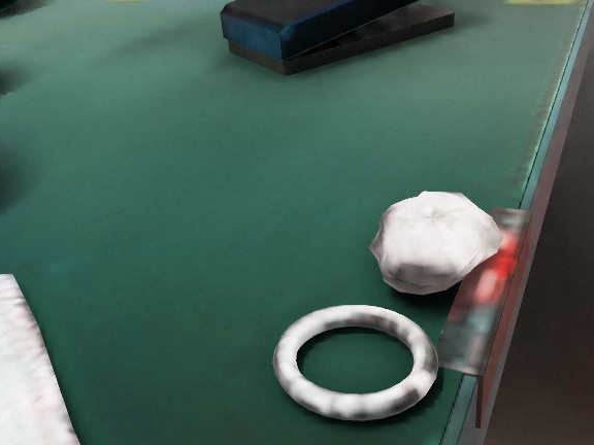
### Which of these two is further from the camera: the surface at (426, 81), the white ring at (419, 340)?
The surface at (426, 81) lies farther out.

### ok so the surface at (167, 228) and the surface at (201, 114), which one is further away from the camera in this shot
The surface at (201, 114), it's more distant.

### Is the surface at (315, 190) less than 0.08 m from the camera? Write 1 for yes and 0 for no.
0

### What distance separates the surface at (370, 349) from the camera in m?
Somewhere near 0.141 m.

